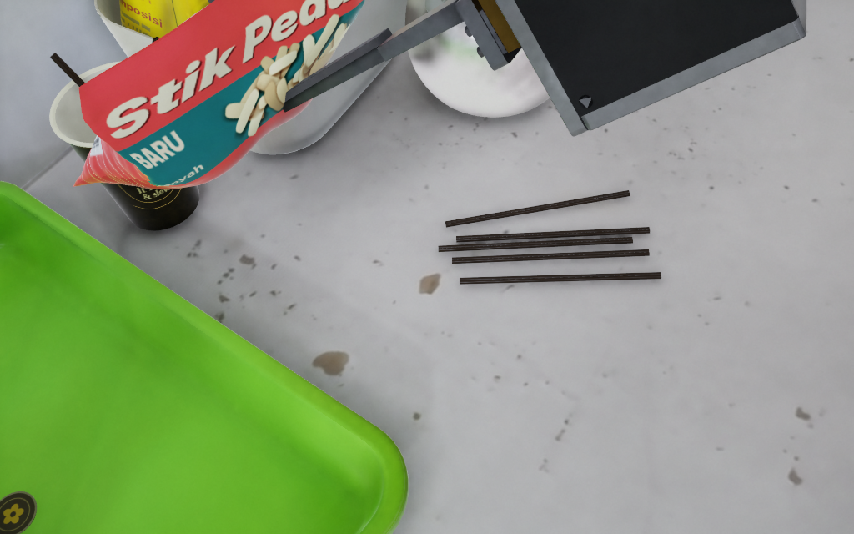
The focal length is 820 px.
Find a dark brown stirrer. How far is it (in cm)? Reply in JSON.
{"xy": [610, 195], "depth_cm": 53.4}
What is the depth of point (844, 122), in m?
0.558
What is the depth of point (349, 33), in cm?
56.1
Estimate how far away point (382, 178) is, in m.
0.564
